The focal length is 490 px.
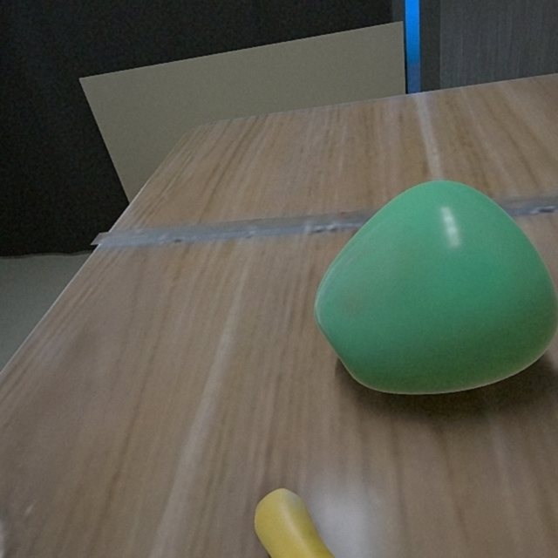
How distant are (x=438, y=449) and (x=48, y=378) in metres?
0.171

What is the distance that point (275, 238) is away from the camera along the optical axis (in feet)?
0.946

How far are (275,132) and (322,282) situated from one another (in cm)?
29.1

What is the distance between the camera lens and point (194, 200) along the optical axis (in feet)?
1.149

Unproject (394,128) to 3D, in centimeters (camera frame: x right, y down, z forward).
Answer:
(9.1, -11.9, 38.9)

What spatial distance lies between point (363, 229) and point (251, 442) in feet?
0.281

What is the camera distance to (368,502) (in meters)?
0.152

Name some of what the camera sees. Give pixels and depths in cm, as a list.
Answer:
- yellow banana [296, 536]: 13.0 cm

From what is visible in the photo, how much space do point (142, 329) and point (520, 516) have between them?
0.576ft

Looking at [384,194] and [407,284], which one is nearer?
[407,284]

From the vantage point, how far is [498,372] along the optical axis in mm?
151

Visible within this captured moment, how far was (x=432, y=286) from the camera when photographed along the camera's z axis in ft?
0.463

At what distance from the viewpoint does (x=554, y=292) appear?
0.476 ft

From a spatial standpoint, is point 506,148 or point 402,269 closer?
point 402,269

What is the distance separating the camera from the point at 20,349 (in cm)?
24.8

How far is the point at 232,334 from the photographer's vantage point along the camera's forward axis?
0.227 metres

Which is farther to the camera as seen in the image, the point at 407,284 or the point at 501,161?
the point at 501,161

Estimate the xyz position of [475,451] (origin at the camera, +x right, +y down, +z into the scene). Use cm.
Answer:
(6.3, 5.6, 15.9)
